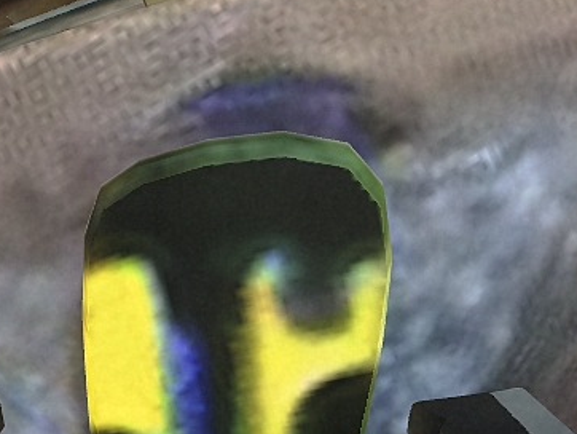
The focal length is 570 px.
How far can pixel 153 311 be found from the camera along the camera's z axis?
6.7 cm

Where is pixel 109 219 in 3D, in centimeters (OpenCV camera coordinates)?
(-2.1, 0.0, 6.5)

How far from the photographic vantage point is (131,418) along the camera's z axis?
0.227 feet

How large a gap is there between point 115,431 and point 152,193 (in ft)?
0.106

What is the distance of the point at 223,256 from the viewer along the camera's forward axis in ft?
0.220

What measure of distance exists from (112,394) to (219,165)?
0.033 m

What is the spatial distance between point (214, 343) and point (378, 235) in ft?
0.079

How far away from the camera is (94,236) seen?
6.5 centimetres

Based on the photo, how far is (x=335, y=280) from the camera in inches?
2.71

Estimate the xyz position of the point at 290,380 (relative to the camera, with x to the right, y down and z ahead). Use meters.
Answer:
(0.001, 0.021, 0.070)

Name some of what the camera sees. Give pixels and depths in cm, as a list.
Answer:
- utility knife [211,362]: 6.9 cm

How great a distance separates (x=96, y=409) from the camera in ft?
0.225

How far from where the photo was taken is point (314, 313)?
69 millimetres

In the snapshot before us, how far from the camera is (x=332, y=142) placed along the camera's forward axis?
69mm
